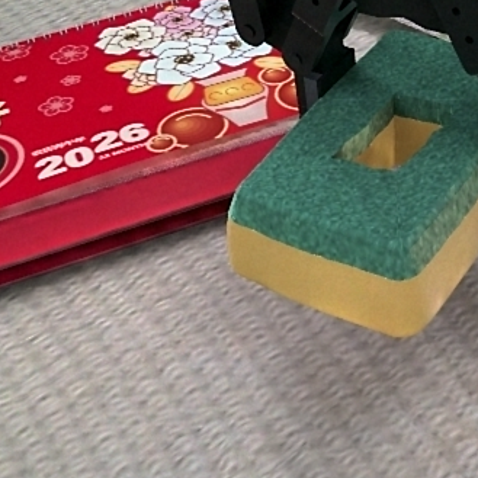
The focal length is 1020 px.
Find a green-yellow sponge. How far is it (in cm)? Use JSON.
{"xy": [374, 259], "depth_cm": 28.8}
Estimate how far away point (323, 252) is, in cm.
29.6
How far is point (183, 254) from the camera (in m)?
0.416
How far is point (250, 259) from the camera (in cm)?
31.4
